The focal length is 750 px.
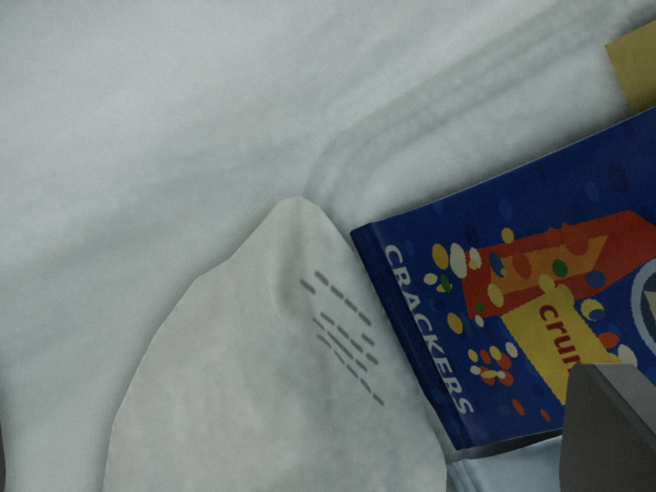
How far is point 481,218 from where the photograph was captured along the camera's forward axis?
7.51 inches

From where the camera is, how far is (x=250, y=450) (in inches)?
6.34

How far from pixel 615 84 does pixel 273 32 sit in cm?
11.9

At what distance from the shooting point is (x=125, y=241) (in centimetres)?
14.2

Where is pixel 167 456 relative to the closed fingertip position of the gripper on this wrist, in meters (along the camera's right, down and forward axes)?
(-0.022, 0.013, 0.027)

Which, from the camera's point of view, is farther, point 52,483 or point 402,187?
point 402,187

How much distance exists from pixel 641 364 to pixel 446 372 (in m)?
0.052

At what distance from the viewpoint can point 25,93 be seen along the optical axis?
74 millimetres

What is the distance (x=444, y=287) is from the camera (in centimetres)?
20.0

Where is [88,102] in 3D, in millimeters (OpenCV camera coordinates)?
(-27, -16, 85)

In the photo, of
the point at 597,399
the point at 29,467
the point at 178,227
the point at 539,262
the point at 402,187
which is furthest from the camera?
the point at 402,187

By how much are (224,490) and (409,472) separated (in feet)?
0.227

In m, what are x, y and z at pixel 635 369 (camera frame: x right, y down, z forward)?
(0.039, 0.016, 0.096)

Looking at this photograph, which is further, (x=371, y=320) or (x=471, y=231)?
(x=371, y=320)

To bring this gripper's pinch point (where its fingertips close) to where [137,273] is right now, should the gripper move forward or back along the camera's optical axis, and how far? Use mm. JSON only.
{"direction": "forward", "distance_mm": 42}

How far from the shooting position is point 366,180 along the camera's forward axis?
8.47 inches

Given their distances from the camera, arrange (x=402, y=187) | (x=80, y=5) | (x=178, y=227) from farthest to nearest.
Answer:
(x=402, y=187) > (x=178, y=227) > (x=80, y=5)

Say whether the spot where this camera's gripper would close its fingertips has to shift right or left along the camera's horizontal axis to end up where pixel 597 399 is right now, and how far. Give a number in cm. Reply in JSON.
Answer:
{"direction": "right", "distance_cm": 3.9}

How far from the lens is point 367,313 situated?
0.711ft

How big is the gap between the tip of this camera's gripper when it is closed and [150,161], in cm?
4.9

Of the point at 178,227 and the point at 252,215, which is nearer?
the point at 178,227

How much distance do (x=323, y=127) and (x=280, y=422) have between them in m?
0.070

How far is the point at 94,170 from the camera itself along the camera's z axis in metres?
0.114

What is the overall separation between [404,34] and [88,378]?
83 mm

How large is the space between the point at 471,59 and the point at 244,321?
8.5 cm

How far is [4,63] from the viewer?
0.216 feet

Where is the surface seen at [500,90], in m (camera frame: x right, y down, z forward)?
(0.044, -0.040, 0.195)
